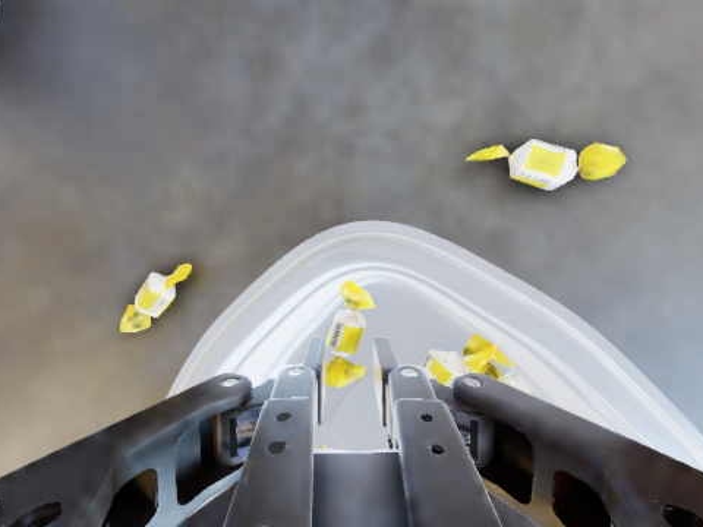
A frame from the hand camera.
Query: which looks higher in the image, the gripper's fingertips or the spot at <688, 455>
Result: The gripper's fingertips are higher in the image.
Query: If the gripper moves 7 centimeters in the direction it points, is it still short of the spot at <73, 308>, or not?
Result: No
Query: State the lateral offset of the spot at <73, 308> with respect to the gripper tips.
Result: Maybe 17.2 centimeters to the left.
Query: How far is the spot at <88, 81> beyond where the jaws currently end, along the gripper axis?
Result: Roughly 4.4 centimeters.
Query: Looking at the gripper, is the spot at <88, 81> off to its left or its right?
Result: The answer is left.
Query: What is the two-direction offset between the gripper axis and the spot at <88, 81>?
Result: It's 15.2 centimeters to the left and 14.8 centimeters up.
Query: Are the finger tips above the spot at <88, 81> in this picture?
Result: No.
